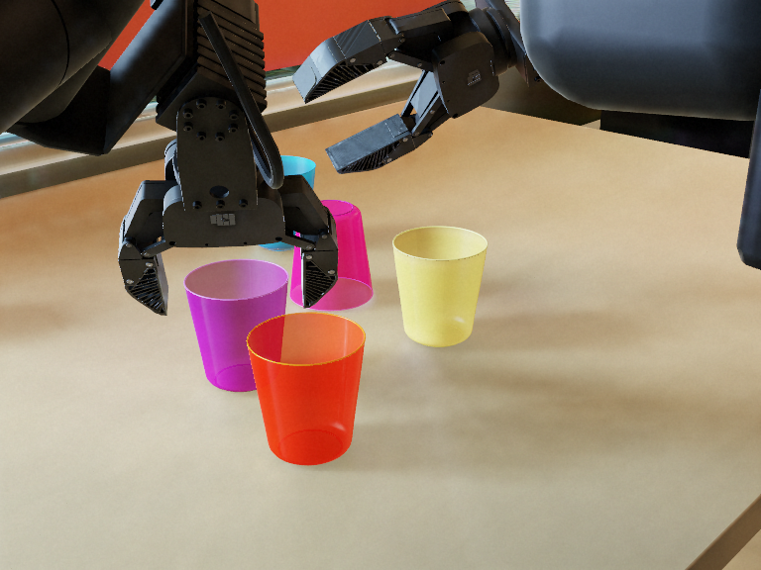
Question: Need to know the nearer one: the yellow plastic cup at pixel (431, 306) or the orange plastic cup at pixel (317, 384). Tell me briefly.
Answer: The orange plastic cup sits closer.

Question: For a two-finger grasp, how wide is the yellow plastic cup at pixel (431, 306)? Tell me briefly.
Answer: Looks like 2.6 in.

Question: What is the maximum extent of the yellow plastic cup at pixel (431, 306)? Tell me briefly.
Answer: around 4.1 in

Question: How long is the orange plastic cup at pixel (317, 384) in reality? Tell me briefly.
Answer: 4.1 in end to end.

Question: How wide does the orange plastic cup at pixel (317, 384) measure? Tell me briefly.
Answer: It's about 2.7 in across.

